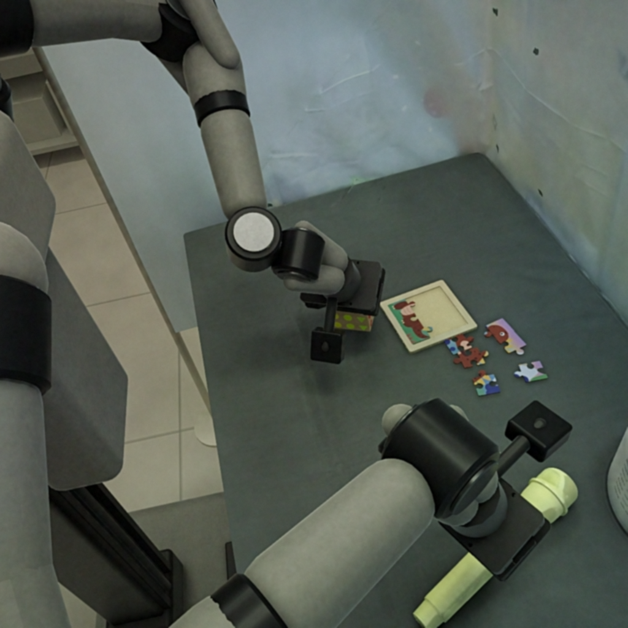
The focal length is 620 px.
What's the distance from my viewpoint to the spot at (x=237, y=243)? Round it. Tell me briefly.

About 68 cm from the camera.

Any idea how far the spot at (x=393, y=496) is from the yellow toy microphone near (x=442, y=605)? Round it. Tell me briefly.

It's about 33 cm.

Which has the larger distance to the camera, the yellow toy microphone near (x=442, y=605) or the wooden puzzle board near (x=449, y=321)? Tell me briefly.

I'd go with the wooden puzzle board.

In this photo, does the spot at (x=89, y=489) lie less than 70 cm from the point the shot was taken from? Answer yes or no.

No.

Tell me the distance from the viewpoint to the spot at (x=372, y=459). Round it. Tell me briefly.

The camera is 80 cm from the spot at (x=372, y=459).

